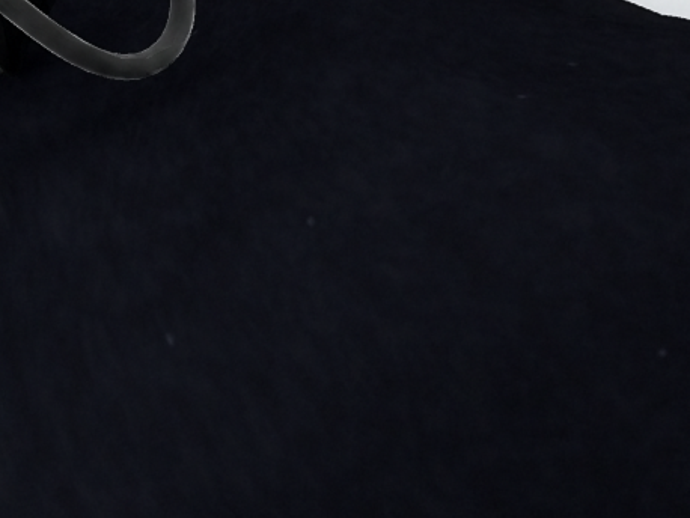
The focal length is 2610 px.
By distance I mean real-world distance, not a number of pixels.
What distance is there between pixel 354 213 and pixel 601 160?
0.174 feet

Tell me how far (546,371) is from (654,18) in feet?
0.355

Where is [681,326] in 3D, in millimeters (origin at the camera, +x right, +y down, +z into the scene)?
(63, 13, 495)

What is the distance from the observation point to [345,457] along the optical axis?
52.0cm

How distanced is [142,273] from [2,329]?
1.39 inches

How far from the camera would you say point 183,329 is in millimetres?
546

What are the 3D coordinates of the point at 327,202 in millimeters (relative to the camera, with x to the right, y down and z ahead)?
(-4, -12, 544)

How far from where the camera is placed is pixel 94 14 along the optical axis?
0.656 metres

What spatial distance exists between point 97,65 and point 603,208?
11.2 cm

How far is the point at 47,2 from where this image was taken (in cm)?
61.2

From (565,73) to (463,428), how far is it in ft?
0.279

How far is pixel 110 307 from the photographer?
21.79 inches

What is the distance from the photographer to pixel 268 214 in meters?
0.547

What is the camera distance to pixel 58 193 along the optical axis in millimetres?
574

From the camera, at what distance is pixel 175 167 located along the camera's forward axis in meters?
0.565

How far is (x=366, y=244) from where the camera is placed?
0.535m

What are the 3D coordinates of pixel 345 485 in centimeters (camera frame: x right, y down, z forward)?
(0.0, 4.5, 51.7)
